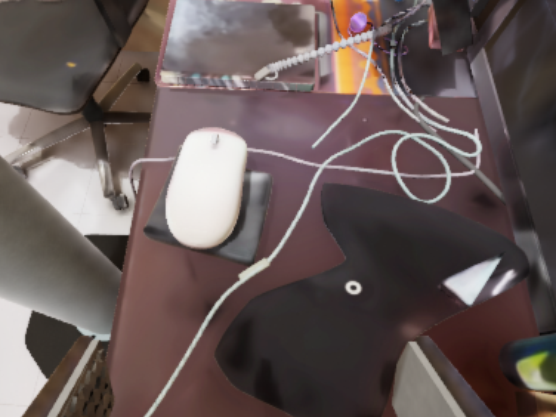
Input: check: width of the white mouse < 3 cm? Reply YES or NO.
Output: NO.
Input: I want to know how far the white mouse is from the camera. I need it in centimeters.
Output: About 27.6 cm.
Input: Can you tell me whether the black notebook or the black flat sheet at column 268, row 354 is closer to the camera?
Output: The black flat sheet.
